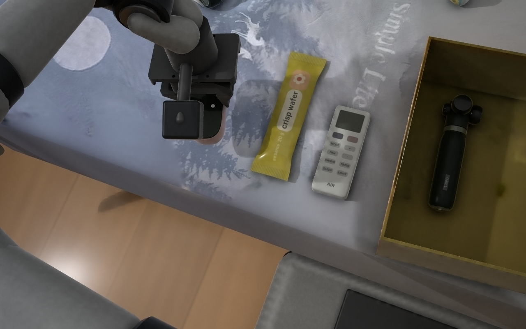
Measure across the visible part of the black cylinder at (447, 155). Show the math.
Actual size ~ 14.7 cm
Edge pixels: (431, 208), (467, 95)
Size in pixels = sqrt((467 - 431)**2 + (208 - 95)**2) = 119 px
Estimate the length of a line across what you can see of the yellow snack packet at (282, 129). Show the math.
Actual size ~ 17.9 cm
Edge pixels: (268, 175), (307, 55)
Size in pixels = sqrt((307 - 268)**2 + (175 - 55)**2) = 126 px
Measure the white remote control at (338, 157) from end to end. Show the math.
Actual size ~ 12.2 cm
Edge pixels: (328, 195), (353, 108)
Size in pixels = sqrt((353 - 328)**2 + (195 - 108)**2) = 91 px
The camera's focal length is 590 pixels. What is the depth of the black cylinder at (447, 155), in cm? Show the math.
Distance from the camera = focal length * actual size / size in pixels = 590 * 14.7 / 119 = 72.9 cm
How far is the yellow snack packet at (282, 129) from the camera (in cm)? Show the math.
Distance from the camera = focal length * actual size / size in pixels = 590 * 17.9 / 126 = 83.8 cm
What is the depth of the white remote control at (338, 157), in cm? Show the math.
Distance from the camera = focal length * actual size / size in pixels = 590 * 12.2 / 91 = 79.1 cm
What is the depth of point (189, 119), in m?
0.64
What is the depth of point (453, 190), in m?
0.71
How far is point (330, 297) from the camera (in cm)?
105.3
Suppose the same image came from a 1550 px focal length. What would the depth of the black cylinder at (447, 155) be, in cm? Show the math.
Distance from the camera = focal length * actual size / size in pixels = 1550 * 14.7 / 119 = 191.5 cm
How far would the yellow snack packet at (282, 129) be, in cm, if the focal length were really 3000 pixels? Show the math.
Distance from the camera = focal length * actual size / size in pixels = 3000 * 17.9 / 126 = 426.2 cm
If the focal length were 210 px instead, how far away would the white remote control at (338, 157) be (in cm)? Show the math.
Distance from the camera = focal length * actual size / size in pixels = 210 * 12.2 / 91 = 28.2 cm
